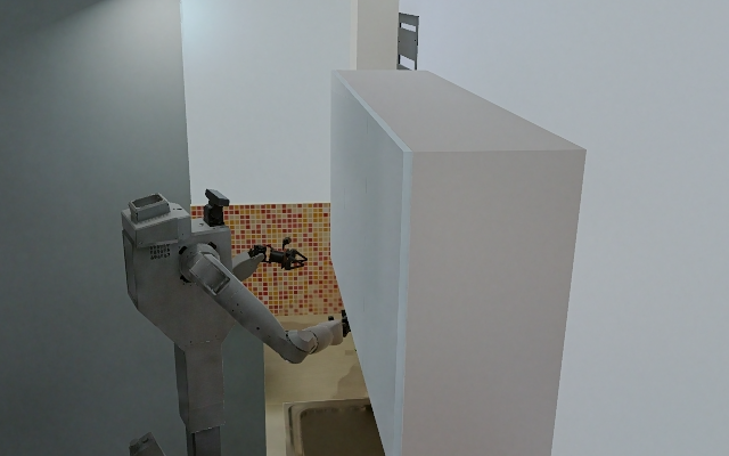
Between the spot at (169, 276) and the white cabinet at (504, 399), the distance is 1.67 meters.
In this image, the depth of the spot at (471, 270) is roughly 1.39 meters.
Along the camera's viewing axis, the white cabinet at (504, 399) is 1.50 meters out.
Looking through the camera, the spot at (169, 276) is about 2.79 meters away.
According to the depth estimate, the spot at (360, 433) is 2.91 meters from the camera.
